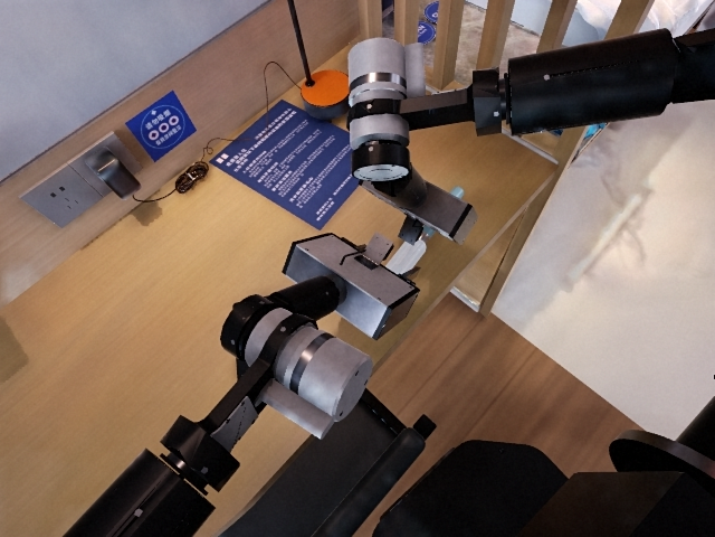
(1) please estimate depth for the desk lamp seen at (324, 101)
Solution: 80.9 centimetres
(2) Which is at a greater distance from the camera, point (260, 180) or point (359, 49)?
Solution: point (260, 180)
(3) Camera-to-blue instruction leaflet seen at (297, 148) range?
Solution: 81.9 centimetres
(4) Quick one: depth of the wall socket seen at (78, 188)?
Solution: 68.4 centimetres
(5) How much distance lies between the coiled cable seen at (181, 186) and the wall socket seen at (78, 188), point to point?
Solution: 16.5 centimetres
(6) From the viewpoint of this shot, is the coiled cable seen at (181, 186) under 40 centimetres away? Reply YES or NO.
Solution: NO
